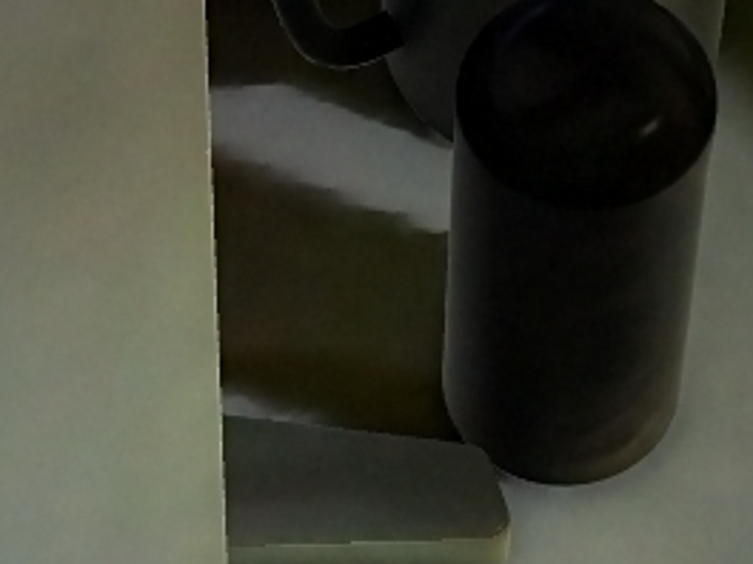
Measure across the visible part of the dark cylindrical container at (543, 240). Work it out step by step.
Real size: about 7.7 cm
Opposite edges: (448, 236), (698, 247)
Apparent size = sqrt((698 - 448)^2 + (247 - 236)^2) = 250 px
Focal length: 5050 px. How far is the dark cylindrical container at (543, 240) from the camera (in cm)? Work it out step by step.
Distance = focal length * real size / apparent size = 5050 * 7.7 / 250 = 155.5 cm
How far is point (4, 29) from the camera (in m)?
0.889
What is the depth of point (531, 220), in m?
1.501
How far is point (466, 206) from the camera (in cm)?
153.0
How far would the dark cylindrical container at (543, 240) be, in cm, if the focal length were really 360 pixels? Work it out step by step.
Distance = focal length * real size / apparent size = 360 * 7.7 / 250 = 11.1 cm
